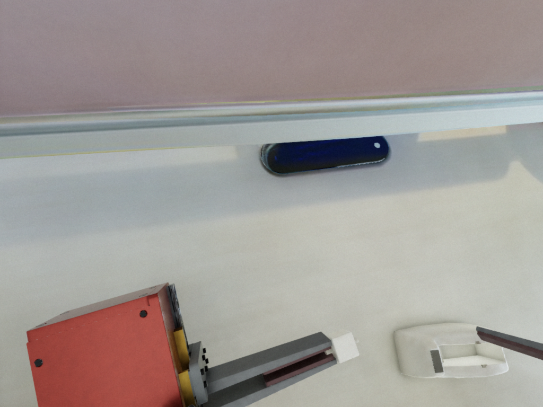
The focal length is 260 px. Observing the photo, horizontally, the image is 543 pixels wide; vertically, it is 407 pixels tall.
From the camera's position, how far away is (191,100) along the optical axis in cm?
23.3

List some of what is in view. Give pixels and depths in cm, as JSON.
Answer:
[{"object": "small white block", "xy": [347, 344], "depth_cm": 19.8}, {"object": "white tape dispenser", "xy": [458, 343], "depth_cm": 30.0}]

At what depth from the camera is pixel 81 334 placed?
15.7 centimetres

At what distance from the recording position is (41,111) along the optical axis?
0.696 ft

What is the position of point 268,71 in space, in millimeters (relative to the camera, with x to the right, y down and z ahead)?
(-2, -109, 219)

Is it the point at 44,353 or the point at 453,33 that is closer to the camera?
the point at 44,353

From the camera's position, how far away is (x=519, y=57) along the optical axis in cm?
26.3

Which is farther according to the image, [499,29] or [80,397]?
[499,29]

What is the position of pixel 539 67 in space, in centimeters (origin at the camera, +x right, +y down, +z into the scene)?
(28.8, -14.7, 28.4)

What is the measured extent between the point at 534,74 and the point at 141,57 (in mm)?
404

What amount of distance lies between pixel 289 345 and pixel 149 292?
0.369 ft

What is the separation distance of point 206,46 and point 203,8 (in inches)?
1.05

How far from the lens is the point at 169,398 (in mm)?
163

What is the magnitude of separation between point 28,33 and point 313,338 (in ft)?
0.916

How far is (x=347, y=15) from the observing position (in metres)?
0.186

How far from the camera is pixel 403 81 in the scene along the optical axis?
26.4 cm

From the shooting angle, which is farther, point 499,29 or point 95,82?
point 499,29

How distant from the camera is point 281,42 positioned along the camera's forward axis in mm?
196
